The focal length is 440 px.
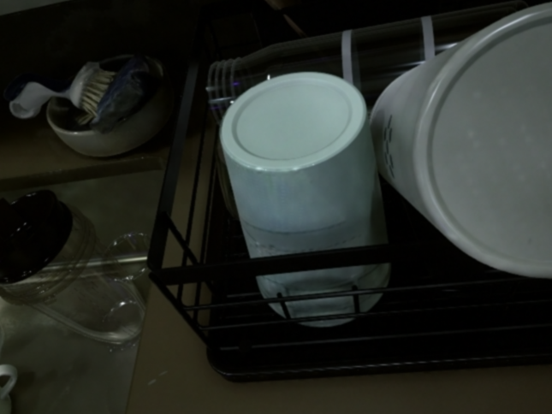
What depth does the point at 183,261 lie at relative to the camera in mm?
255

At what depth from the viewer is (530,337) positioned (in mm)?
263

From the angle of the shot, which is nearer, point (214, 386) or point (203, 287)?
point (214, 386)

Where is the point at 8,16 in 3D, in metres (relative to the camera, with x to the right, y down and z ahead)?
(-0.299, -0.213, 0.480)

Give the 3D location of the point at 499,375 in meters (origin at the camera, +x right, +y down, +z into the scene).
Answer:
(0.130, 0.098, 0.258)

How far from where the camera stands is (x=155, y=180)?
48.8 cm

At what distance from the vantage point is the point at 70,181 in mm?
468

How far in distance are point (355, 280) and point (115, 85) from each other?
301 mm

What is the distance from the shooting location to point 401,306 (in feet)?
0.949

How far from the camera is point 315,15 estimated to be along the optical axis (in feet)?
1.095

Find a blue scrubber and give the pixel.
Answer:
(134,88)

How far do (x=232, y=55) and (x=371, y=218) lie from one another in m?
0.366

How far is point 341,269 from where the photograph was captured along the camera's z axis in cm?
23.3

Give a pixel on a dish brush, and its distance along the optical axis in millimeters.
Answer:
[37,84], 456 millimeters

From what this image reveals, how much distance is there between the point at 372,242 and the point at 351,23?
19.1cm

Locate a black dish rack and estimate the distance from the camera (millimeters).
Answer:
(246, 330), 299 millimeters

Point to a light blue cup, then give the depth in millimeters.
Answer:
(280,174), 182 millimeters

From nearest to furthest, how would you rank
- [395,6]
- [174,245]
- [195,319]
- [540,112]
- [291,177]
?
[540,112], [291,177], [195,319], [395,6], [174,245]

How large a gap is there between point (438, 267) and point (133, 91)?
283 millimetres

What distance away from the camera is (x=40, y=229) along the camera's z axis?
360 mm

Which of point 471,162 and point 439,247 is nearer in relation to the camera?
point 471,162
